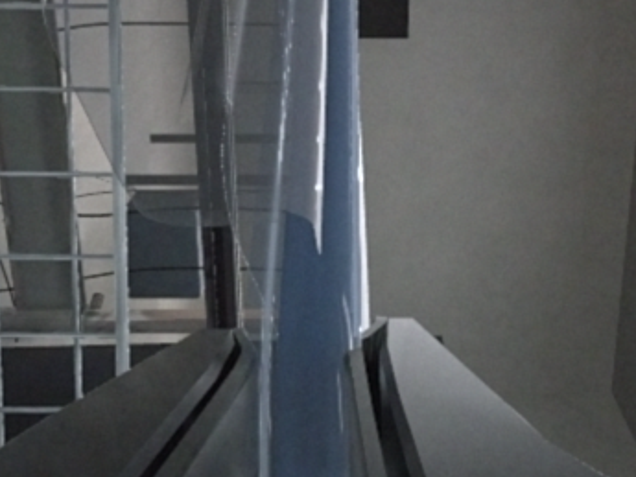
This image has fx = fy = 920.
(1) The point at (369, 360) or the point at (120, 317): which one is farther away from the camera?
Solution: The point at (120, 317)
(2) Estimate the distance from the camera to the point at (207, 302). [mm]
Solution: 1100 mm
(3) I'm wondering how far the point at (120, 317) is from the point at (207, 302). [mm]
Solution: 816 mm
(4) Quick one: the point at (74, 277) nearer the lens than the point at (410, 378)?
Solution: No
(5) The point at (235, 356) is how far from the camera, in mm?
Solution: 76 mm
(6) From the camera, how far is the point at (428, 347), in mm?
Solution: 68 mm
